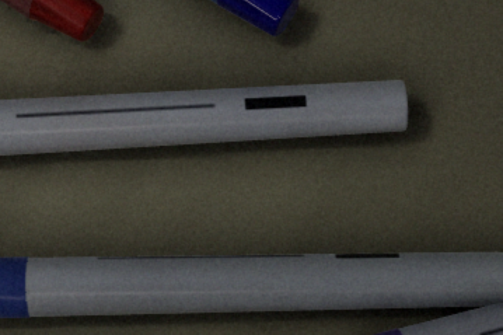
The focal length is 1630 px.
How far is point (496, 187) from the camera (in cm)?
34.2
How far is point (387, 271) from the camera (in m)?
0.324
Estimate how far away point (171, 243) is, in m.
0.341
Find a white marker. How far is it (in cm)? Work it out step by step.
Location: (345, 289)
Edges: (234, 255), (235, 312)
Size in pixels = √((235 - 234)² + (312 - 255)²) = 57 px
Actual size ≈ 1.1 cm
Depth = focal length · actual size / size in pixels = 1630 · 1.1 / 57 = 31.5 cm
